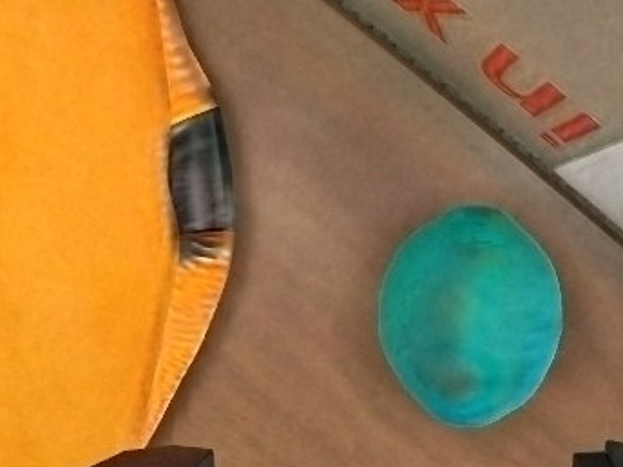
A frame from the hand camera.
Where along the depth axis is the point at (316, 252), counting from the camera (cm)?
18.8 cm
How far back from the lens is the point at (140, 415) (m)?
0.187 m
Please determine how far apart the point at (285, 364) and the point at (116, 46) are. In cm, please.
10.8 cm
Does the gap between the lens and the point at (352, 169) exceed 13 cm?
Yes
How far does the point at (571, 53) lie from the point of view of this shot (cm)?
12.1 cm
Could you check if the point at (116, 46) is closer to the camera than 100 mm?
No
